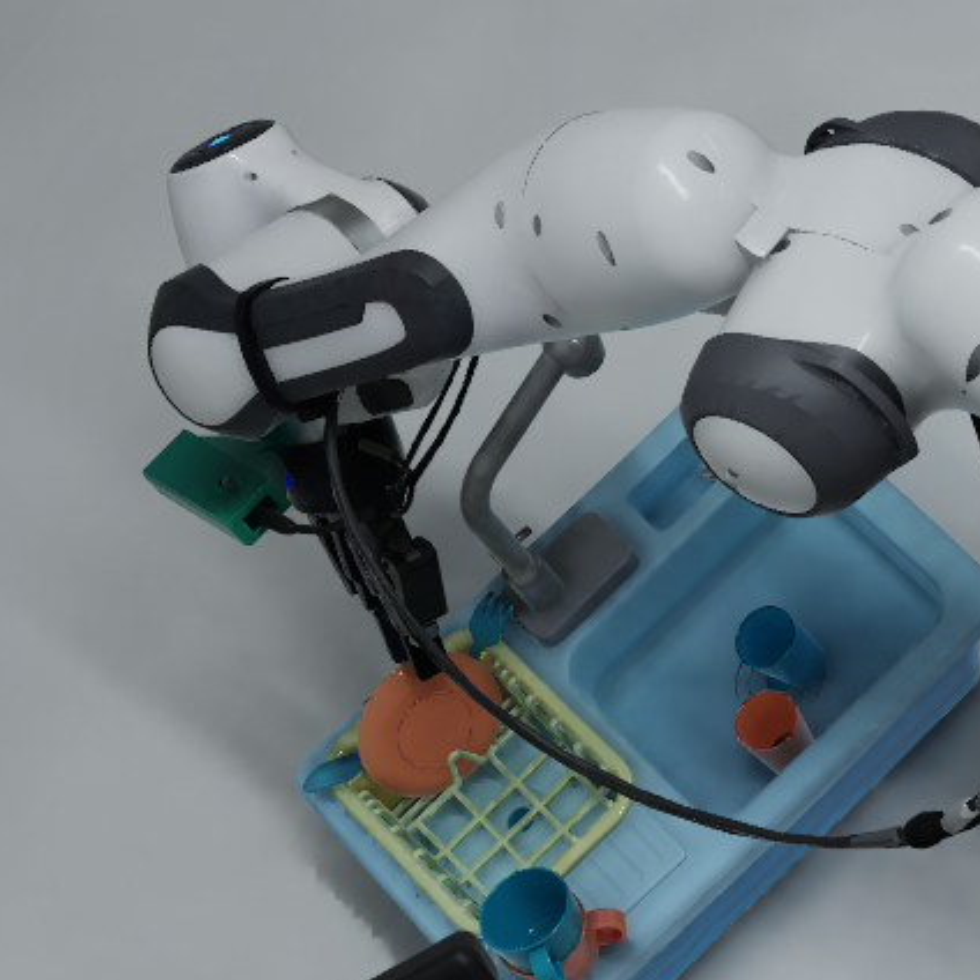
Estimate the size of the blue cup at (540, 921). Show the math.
Actual span ≈ 5.8 cm
Edge pixels: (508, 961), (568, 887)
Span in the image = sqrt((568 - 508)^2 + (961 - 887)^2) = 95 px
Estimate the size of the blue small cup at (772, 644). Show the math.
Actual span ≈ 6.0 cm
Edge pixels: (745, 617), (812, 683)
Span in the image = sqrt((812 - 745)^2 + (683 - 617)^2) = 94 px
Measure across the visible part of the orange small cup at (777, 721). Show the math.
Actual span ≈ 3.9 cm
Edge pixels: (749, 750), (794, 705)
Span in the image = sqrt((794 - 749)^2 + (750 - 705)^2) = 64 px
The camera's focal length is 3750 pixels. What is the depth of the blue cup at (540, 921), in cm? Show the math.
Depth = focal length * actual span / span in the image = 3750 * 5.8 / 95 = 228.9 cm
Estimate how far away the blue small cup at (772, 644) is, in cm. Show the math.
Depth = focal length * actual span / span in the image = 3750 * 6.0 / 94 = 239.4 cm
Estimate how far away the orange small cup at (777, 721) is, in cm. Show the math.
Depth = focal length * actual span / span in the image = 3750 * 3.9 / 64 = 228.5 cm
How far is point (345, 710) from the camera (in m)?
2.476
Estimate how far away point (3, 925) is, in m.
2.502
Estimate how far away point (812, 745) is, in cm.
221.9
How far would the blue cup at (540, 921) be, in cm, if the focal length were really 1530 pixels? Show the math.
Depth = focal length * actual span / span in the image = 1530 * 5.8 / 95 = 93.4 cm
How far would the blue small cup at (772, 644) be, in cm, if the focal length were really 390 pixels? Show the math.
Depth = focal length * actual span / span in the image = 390 * 6.0 / 94 = 24.9 cm
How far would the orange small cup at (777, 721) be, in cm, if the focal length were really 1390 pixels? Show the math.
Depth = focal length * actual span / span in the image = 1390 * 3.9 / 64 = 84.7 cm
